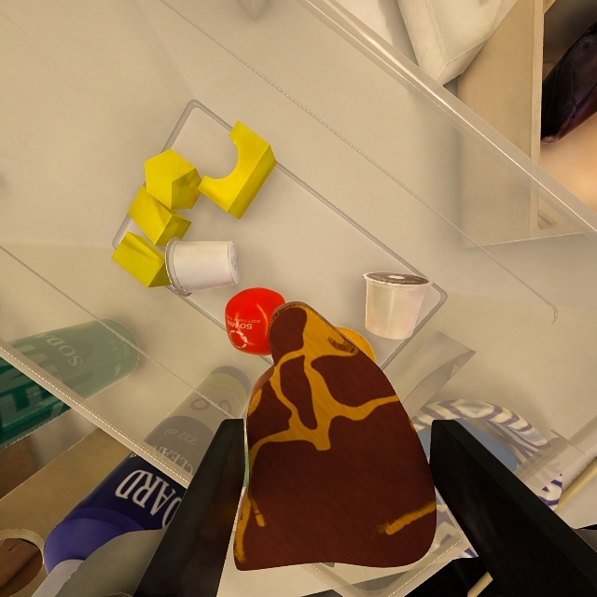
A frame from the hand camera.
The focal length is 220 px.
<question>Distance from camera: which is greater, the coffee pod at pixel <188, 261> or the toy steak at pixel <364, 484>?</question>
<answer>The coffee pod.</answer>
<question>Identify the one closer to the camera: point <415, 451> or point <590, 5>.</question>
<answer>Point <415, 451>.</answer>
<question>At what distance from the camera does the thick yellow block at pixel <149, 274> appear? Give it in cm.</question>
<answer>17.9 cm.</answer>
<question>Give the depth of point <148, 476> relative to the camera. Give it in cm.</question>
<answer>10.5 cm.</answer>
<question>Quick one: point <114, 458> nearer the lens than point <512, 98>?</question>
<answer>No.</answer>
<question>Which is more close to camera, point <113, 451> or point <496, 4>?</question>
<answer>Point <496, 4>.</answer>
